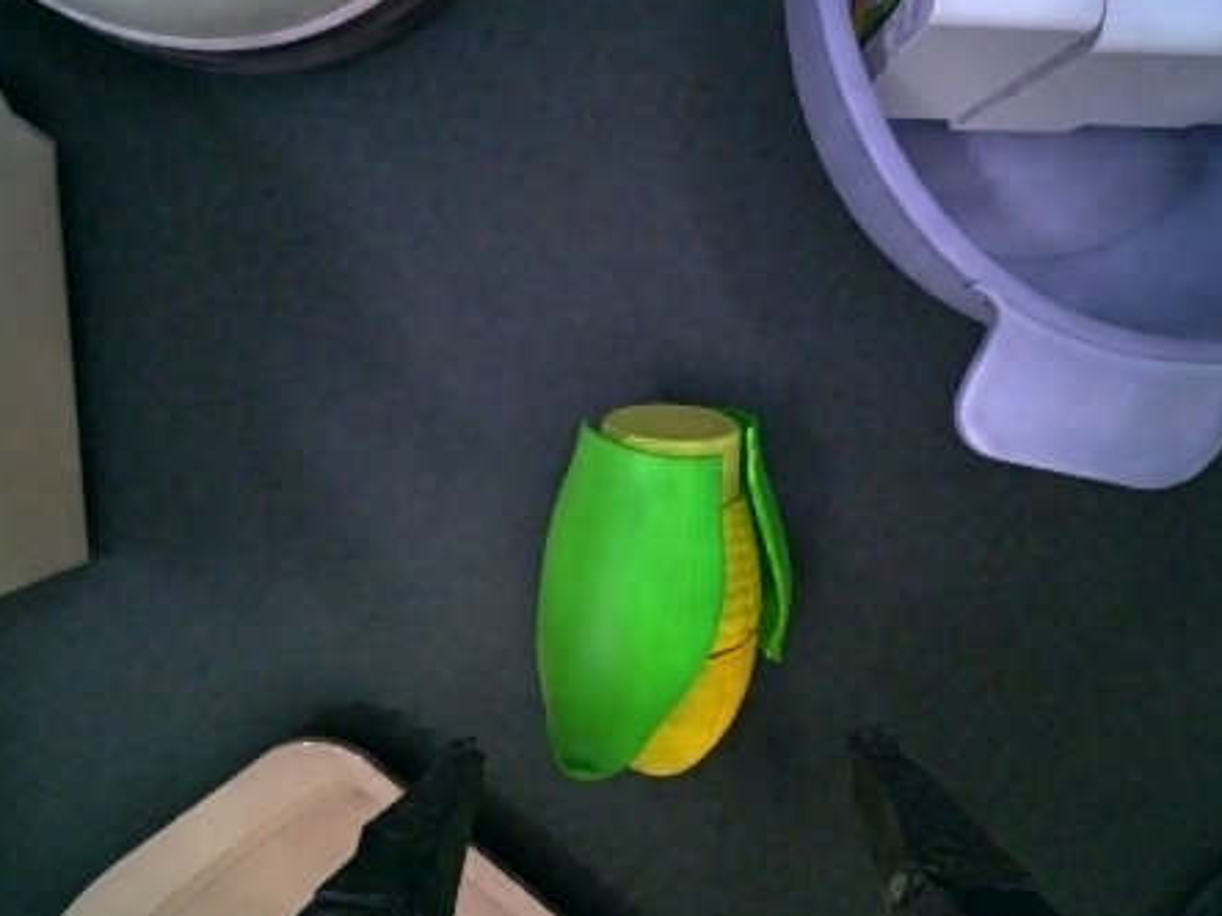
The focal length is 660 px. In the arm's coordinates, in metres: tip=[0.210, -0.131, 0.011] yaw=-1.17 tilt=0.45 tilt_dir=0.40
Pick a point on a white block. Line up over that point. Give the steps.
White block: pixel (1217, 28)
Going straight down, the gripper lands at: (665, 725)
Gap right in the image ~ 0.068 m
Gap up in the image ~ 0.109 m
Image right, in the arm's axes = (cos(yaw), sin(yaw)) = (cos(-1.17), sin(-1.17)) = (0.390, -0.921)
Image up, in the arm's axes = (-sin(yaw), cos(yaw)) = (0.921, 0.390)
Move = gap right * image right + gap up * image up = 0.068 * (0.390, -0.921) + 0.109 * (0.921, 0.390) = (0.127, -0.020) m
Goal = tip + move = (0.210, -0.131) + (0.127, -0.020) = (0.337, -0.151) m
Length of the move = sqrt(0.127**2 + (-0.020)**2) = 0.129 m
Lined up to begin with (within 0.02 m)? 0.129 >= 0.02, so no
